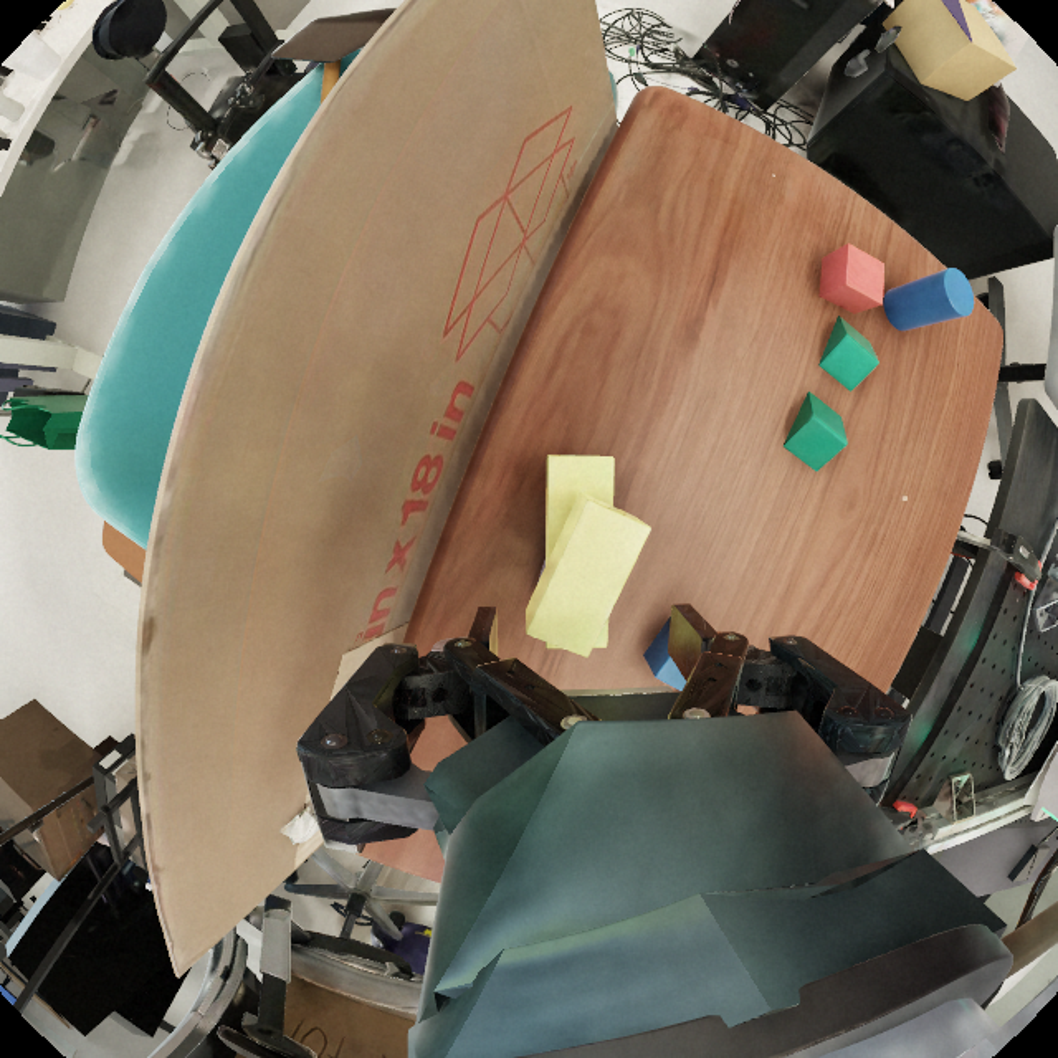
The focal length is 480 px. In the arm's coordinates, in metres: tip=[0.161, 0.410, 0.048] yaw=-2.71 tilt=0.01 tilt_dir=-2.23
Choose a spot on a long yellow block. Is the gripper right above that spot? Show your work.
Long yellow block: pixel (559, 478)
Going straight down, the gripper lands at: (576, 601)
Error right in the picture ≈ -0.009 m
Error up in the picture ≈ 0.057 m
Picture right, in the arm's axes = (cos(yaw), sin(yaw)) = (cos(-2.71), sin(-2.71)) = (-0.908, -0.418)
Picture up, in the arm's axes = (-sin(yaw), cos(yaw)) = (0.418, -0.908)
Move = error right × picture right + error up × picture up = -0.009 × (-0.908, -0.418) + 0.057 × (0.418, -0.908) = (0.032, -0.048) m
Goal = tip + move = (0.161, 0.410) + (0.032, -0.048) = (0.193, 0.362) m
Distance to move = √(0.032² + (-0.048)²) = 0.058 m
Lined up (within 0.02 m)? 0.058 ≥ 0.02, so no
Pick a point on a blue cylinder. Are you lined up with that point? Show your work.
Blue cylinder: pixel (910, 309)
Going straight down, the gripper lands at: (576, 601)
Error right in the picture ≈ 0.213 m
Error up in the picture ≈ 0.169 m
Picture right, in the arm's axes = (cos(yaw), sin(yaw)) = (cos(-2.71), sin(-2.71)) = (-0.908, -0.418)
Picture up, in the arm's axes = (-sin(yaw), cos(yaw)) = (0.418, -0.908)
Move = error right × picture right + error up × picture up = 0.213 × (-0.908, -0.418) + 0.169 × (0.418, -0.908) = (-0.123, -0.242) m
Goal = tip + move = (0.161, 0.410) + (-0.123, -0.242) = (0.038, 0.168) m
Distance to move = √((-0.123)² + (-0.242)²) = 0.271 m
Lined up (within 0.02 m)? 0.271 ≥ 0.02, so no
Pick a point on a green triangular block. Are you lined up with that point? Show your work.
Green triangular block: pixel (822, 422)
Going straight down, the gripper lands at: (576, 601)
Error right in the picture ≈ 0.141 m
Error up in the picture ≈ 0.090 m
Picture right, in the arm's axes = (cos(yaw), sin(yaw)) = (cos(-2.71), sin(-2.71)) = (-0.908, -0.418)
Picture up, in the arm's axes = (-sin(yaw), cos(yaw)) = (0.418, -0.908)
Move = error right × picture right + error up × picture up = 0.141 × (-0.908, -0.418) + 0.090 × (0.418, -0.908) = (-0.090, -0.141) m
Goal = tip + move = (0.161, 0.410) + (-0.090, -0.141) = (0.071, 0.269) m
Distance to move = √((-0.090)² + (-0.141)²) = 0.167 m
Lined up (within 0.02 m)? 0.167 ≥ 0.02, so no
